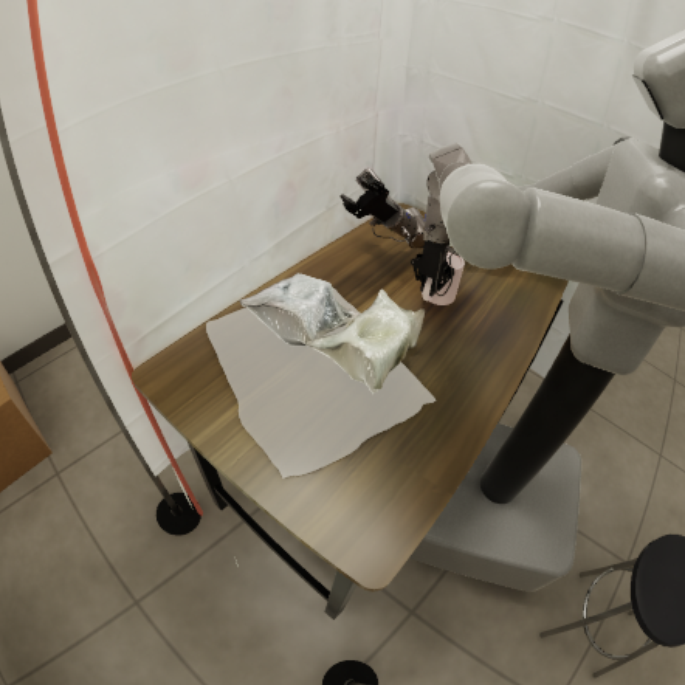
proximity winner point (x=126, y=523) vs the crumpled shiny wrapping at (x=377, y=332) ... The crumpled shiny wrapping at (x=377, y=332).
the stool at (x=670, y=614) z-depth ... 65.3 centimeters.
point (x=369, y=470) z distance from camera ... 65.2 centimeters.
viewer distance to point (x=354, y=654) ... 99.8 centimeters.
